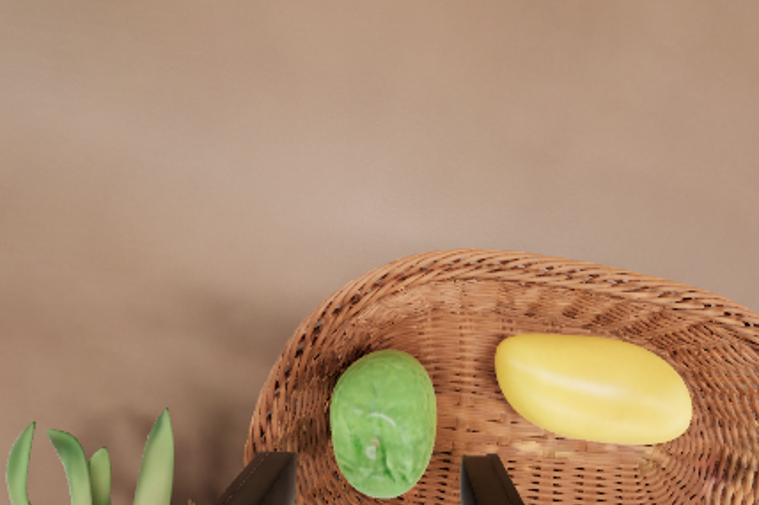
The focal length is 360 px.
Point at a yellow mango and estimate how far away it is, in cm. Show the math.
Position in the image: (637, 390)
Edge pixels: (498, 379), (691, 398)
Size in the image = √((691 - 498)² + (398 - 379)²) = 194 px
Real size ≈ 11.2 cm
Depth = focal length · real size / size in the image = 360 · 11.2 / 194 = 20.8 cm
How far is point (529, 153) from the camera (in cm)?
28.0
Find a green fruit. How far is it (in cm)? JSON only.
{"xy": [373, 426], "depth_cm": 18.0}
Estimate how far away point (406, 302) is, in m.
0.226
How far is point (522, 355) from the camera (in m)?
0.215
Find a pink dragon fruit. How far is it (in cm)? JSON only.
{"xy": [86, 488], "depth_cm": 18.7}
